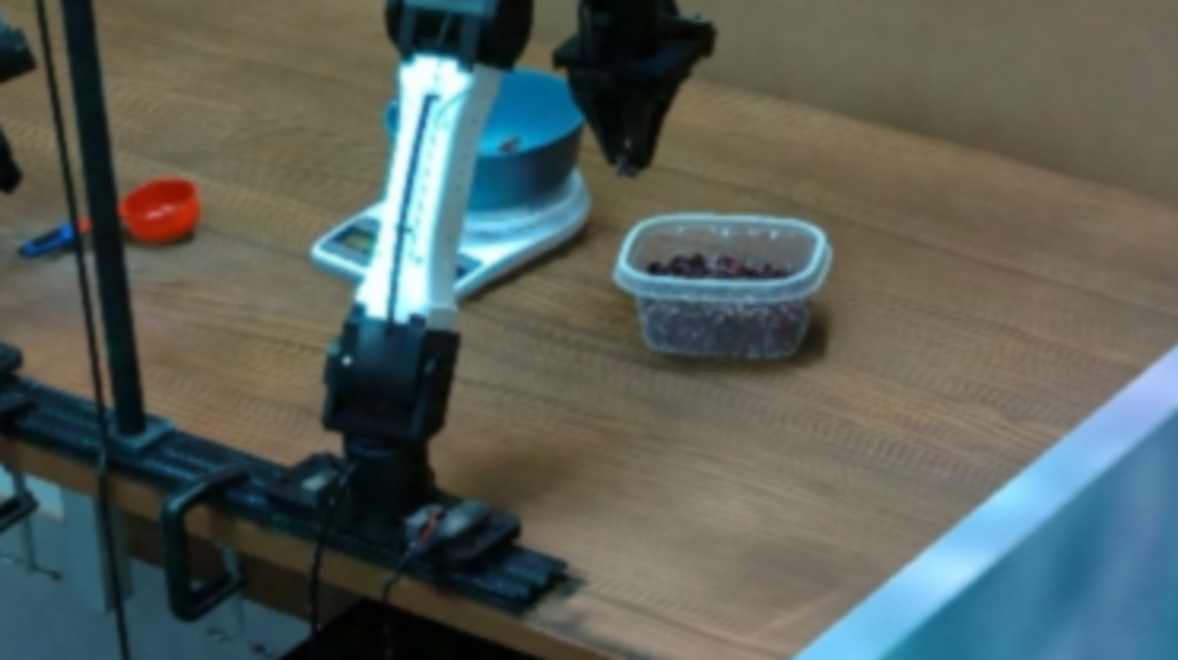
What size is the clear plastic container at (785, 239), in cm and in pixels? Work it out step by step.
Actual size ≈ 15.8 cm
Edges: (619, 285), (821, 285)
Apparent size = 821 − 619 = 202 px
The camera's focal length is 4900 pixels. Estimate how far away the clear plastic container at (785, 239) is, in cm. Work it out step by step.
Distance from the camera = focal length × actual size ÷ apparent size = 4900 × 15.8 ÷ 202 = 383.3 cm
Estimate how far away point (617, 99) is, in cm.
387.2
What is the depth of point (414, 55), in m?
3.579
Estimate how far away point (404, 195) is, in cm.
356.5
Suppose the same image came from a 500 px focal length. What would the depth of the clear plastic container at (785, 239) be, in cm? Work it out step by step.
Distance from the camera = focal length × actual size ÷ apparent size = 500 × 15.8 ÷ 202 = 39.1 cm
